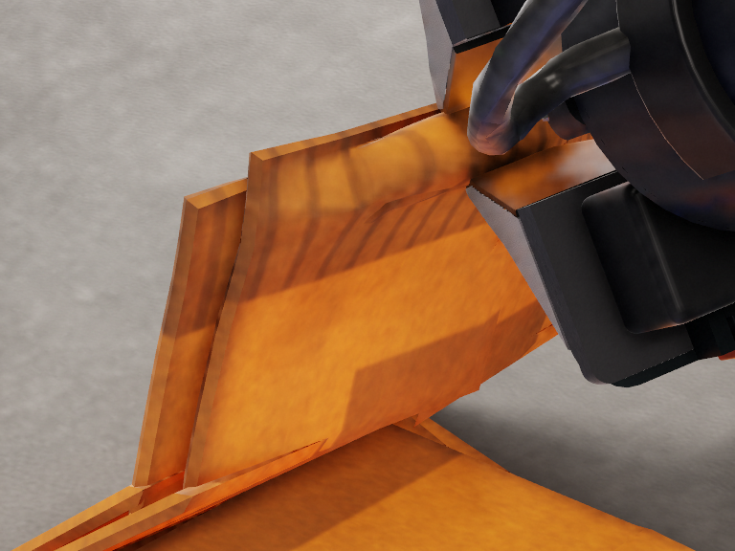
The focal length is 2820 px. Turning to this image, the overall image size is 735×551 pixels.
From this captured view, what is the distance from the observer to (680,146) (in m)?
0.38

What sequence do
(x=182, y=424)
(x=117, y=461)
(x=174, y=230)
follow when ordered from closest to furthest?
(x=182, y=424) < (x=117, y=461) < (x=174, y=230)

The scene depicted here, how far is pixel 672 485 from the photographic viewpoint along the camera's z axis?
0.66 m

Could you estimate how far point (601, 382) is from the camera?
42.5 centimetres

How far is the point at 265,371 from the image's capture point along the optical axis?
1.698 ft

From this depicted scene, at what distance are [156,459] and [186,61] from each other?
346 mm

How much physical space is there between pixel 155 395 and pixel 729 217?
14.7 cm

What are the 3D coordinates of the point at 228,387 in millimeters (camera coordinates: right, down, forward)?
(-25, 20, 513)

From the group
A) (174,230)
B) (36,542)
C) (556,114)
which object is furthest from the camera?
(174,230)

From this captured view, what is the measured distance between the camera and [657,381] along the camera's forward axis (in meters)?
0.70

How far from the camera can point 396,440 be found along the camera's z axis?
2.089ft

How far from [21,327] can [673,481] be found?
0.17 metres

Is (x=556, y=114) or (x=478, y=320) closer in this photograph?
(x=556, y=114)

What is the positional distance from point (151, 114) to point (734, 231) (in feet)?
1.40

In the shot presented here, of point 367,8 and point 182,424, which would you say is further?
point 367,8

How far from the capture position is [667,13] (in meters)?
0.37

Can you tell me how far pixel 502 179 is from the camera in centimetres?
47.2

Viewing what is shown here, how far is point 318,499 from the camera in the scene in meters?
0.61

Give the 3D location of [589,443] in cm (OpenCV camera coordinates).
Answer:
(5.3, 4.0, 67.6)

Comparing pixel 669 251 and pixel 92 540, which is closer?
pixel 669 251

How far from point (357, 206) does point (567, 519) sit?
0.14 metres

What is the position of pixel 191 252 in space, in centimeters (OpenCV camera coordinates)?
(-3.0, -0.4, 48.8)

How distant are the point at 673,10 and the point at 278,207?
134mm
